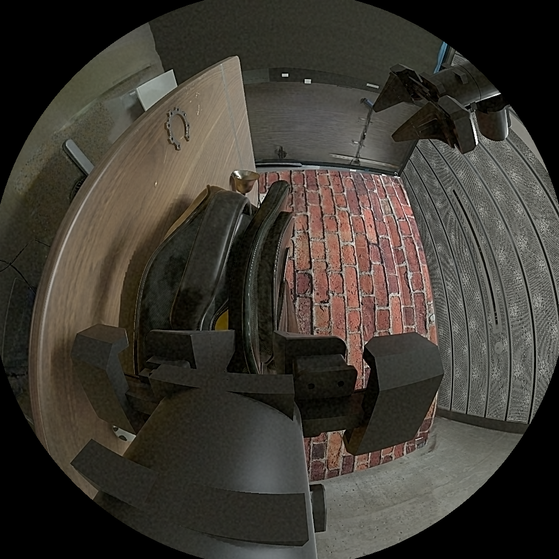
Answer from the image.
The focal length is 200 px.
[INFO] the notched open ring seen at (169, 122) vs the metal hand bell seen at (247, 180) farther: the metal hand bell
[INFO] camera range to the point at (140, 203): 6.0 inches
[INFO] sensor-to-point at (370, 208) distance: 37.0 inches
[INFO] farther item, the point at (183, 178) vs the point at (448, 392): the point at (448, 392)
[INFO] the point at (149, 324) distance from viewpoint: 5.1 inches
